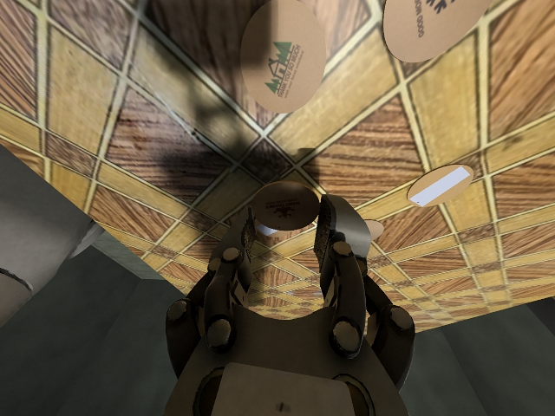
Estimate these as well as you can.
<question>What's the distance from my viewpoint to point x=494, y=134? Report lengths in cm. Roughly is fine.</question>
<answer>13 centimeters</answer>
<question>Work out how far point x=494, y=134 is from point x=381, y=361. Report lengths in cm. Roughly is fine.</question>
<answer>19 centimeters</answer>
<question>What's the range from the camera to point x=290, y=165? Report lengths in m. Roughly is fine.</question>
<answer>0.16 meters</answer>
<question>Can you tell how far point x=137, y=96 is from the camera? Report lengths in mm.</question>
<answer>121 millimeters</answer>
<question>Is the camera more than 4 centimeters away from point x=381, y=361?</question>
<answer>Yes</answer>
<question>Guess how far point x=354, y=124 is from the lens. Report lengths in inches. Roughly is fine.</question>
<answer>5 inches</answer>
